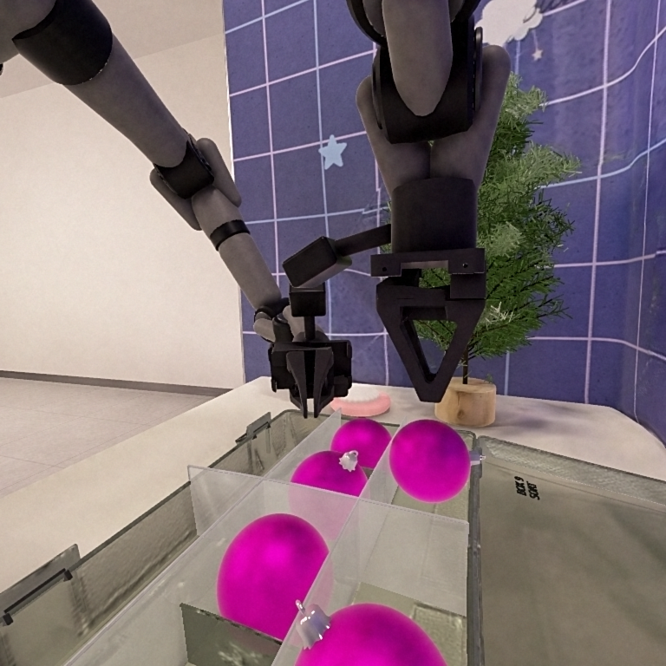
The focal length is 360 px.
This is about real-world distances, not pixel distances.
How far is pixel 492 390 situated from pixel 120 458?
1.438 ft

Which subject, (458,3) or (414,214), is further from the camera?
(414,214)

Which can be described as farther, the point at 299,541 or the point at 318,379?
the point at 318,379

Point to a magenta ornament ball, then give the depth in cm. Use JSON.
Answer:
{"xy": [429, 447], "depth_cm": 24.2}

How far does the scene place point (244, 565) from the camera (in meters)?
0.163

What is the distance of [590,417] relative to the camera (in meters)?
0.467

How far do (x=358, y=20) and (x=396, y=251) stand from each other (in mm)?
122

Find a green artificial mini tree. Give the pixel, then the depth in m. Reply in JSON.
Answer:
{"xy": [467, 395], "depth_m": 0.441}

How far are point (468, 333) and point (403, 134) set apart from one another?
0.126 m

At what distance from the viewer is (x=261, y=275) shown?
0.566 m

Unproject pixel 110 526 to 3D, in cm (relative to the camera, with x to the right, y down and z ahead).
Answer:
(-17.0, 14.8, 27.2)

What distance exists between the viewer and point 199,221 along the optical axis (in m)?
0.575

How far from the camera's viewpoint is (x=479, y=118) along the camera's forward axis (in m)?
0.201

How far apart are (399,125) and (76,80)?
370mm

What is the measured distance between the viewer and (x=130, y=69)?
0.403 metres

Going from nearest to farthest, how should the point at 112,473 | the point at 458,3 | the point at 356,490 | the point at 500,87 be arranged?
the point at 458,3 < the point at 500,87 < the point at 356,490 < the point at 112,473

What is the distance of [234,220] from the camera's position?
0.569 m

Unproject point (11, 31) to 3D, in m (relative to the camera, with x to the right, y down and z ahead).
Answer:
(-0.280, -0.263, 0.310)

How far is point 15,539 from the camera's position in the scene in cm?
26.0
